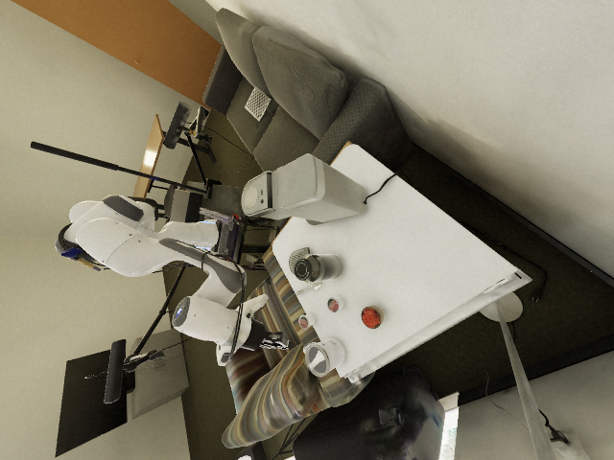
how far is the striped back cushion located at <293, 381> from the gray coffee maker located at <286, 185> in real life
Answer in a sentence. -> A straight line from the gray coffee maker located at <286, 185> to the striped back cushion located at <293, 381> would be 72.8cm long.
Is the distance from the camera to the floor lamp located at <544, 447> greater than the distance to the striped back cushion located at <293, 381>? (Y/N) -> N.
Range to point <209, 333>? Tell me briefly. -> From the viewpoint of this photo, point <209, 333> is 46.3cm away.
